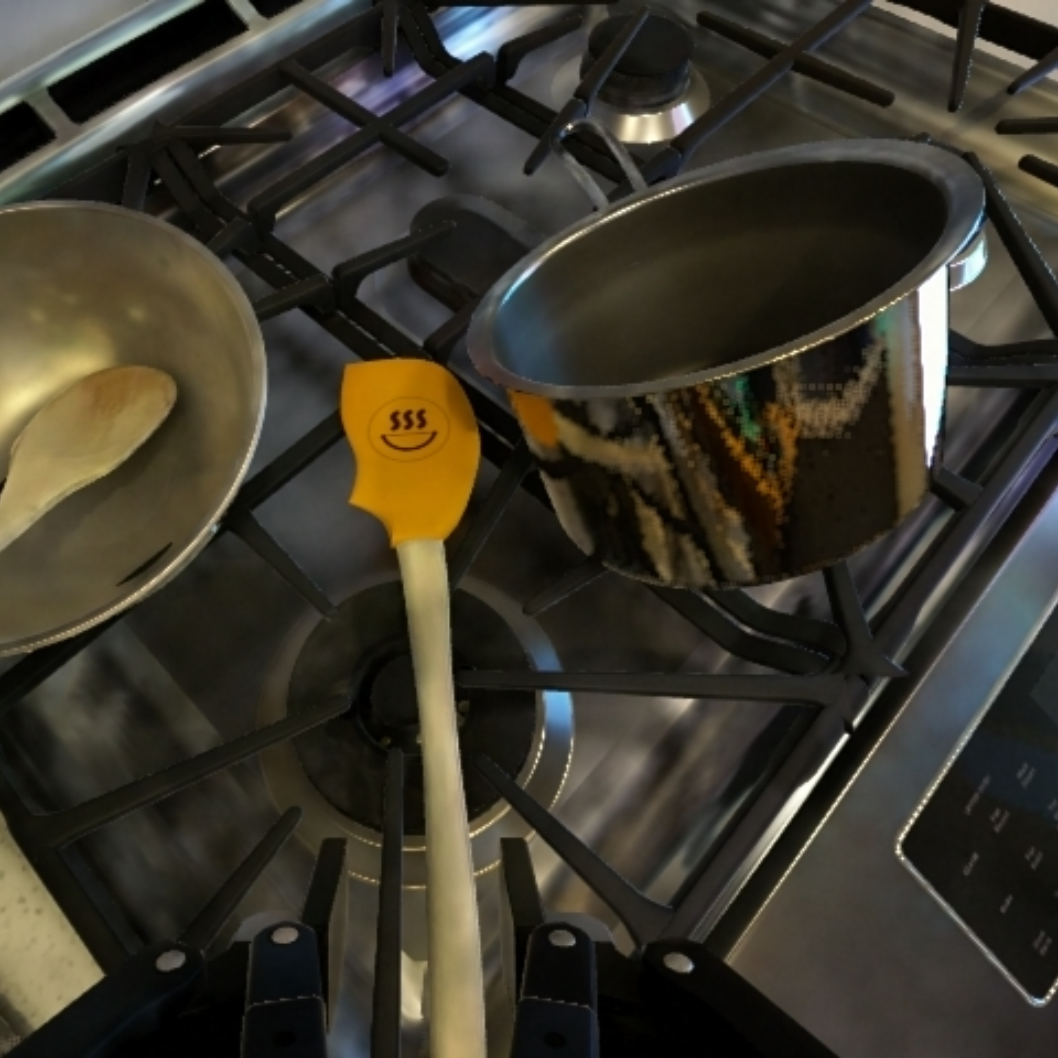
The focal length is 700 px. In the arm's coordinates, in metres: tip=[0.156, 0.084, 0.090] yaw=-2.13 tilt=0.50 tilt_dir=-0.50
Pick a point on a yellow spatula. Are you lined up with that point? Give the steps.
Yellow spatula: pixel (406, 481)
Spot straight below the gripper: (435, 877)
Error right in the picture ~ -0.013 m
Error up in the picture ~ 0.160 m
Picture right, in the arm's axes = (cos(yaw), sin(yaw)) = (cos(-2.13), sin(-2.13)) = (-0.531, -0.848)
Picture up, in the arm's axes = (-sin(yaw), cos(yaw)) = (0.848, -0.531)
Move = error right * picture right + error up * picture up = -0.013 * (-0.531, -0.848) + 0.160 * (0.848, -0.531) = (0.143, -0.074) m
New position = tip + move = (0.156, 0.084) + (0.143, -0.074) = (0.299, 0.010) m
Distance to move = sqrt(0.143**2 + (-0.074)**2) = 0.161 m
Lined up (within 0.02 m)? 0.161 >= 0.02, so no
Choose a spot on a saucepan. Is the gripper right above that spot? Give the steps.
Saucepan: pixel (713, 364)
Spot straight below the gripper: (435, 877)
Error right in the picture ~ 0.142 m
Error up in the picture ~ 0.235 m
Picture right, in the arm's axes = (cos(yaw), sin(yaw)) = (cos(-2.13), sin(-2.13)) = (-0.531, -0.848)
Picture up, in the arm's axes = (-sin(yaw), cos(yaw)) = (0.848, -0.531)
Move = error right * picture right + error up * picture up = 0.142 * (-0.531, -0.848) + 0.235 * (0.848, -0.531) = (0.124, -0.245) m
New position = tip + move = (0.156, 0.084) + (0.124, -0.245) = (0.280, -0.161) m
Distance to move = sqrt(0.124**2 + (-0.245)**2) = 0.275 m
Lined up (within 0.02 m)? 0.275 >= 0.02, so no
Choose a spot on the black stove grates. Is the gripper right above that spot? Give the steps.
Black stove grates: pixel (770, 796)
Spot straight below the gripper: (435, 877)
Error right in the picture ~ 0.126 m
Error up in the picture ~ 0.027 m
Picture right, in the arm's axes = (cos(yaw), sin(yaw)) = (cos(-2.13), sin(-2.13)) = (-0.531, -0.848)
Picture up, in the arm's axes = (-sin(yaw), cos(yaw)) = (0.848, -0.531)
Move = error right * picture right + error up * picture up = 0.126 * (-0.531, -0.848) + 0.027 * (0.848, -0.531) = (-0.044, -0.121) m
New position = tip + move = (0.156, 0.084) + (-0.044, -0.121) = (0.112, -0.037) m
Distance to move = sqrt((-0.044)**2 + (-0.121)**2) = 0.129 m
Lined up (within 0.02 m)? 0.129 >= 0.02, so no
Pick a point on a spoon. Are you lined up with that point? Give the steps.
Spoon: pixel (98, 428)
Spot straight below the gripper: (435, 877)
Error right in the picture ~ -0.149 m
Error up in the picture ~ 0.178 m
Picture right, in the arm's axes = (cos(yaw), sin(yaw)) = (cos(-2.13), sin(-2.13)) = (-0.531, -0.848)
Picture up, in the arm's axes = (-sin(yaw), cos(yaw)) = (0.848, -0.531)
Move = error right * picture right + error up * picture up = -0.149 * (-0.531, -0.848) + 0.178 * (0.848, -0.531) = (0.230, 0.032) m
New position = tip + move = (0.156, 0.084) + (0.230, 0.032) = (0.386, 0.116) m
Distance to move = sqrt(0.230**2 + 0.032**2) = 0.232 m
Lined up (within 0.02 m)? 0.232 >= 0.02, so no
